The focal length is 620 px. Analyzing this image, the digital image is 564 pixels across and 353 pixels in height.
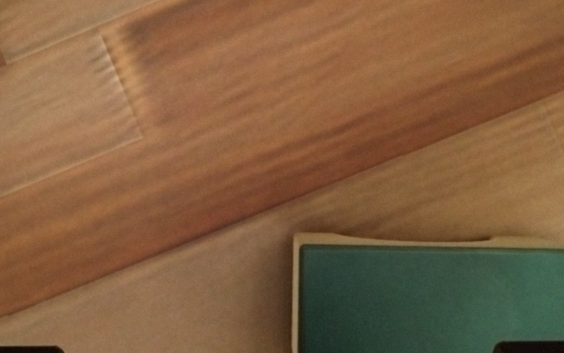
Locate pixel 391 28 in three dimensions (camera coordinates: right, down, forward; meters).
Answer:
(0.028, -0.038, 0.161)

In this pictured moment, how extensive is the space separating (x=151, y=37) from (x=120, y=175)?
0.037 metres

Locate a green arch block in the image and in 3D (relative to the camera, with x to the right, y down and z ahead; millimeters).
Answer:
(461, 317), at (37, 29, 131)

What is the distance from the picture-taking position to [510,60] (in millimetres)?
162

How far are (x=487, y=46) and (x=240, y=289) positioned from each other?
8.9 cm

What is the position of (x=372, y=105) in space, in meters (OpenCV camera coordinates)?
(0.023, -0.018, 0.161)

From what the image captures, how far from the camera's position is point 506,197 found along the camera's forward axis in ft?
0.531

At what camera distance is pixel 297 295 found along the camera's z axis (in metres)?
0.134

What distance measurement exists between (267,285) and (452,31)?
8.1 centimetres

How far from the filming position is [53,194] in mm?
159

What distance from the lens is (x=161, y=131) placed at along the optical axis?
0.523 ft

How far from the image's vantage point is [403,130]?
0.528 ft

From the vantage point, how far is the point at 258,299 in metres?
0.160

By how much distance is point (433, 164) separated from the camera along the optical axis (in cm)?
16.1

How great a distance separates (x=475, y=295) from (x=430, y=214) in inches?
1.33

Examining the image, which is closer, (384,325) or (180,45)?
(384,325)

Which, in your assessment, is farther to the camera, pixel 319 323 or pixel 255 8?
pixel 255 8
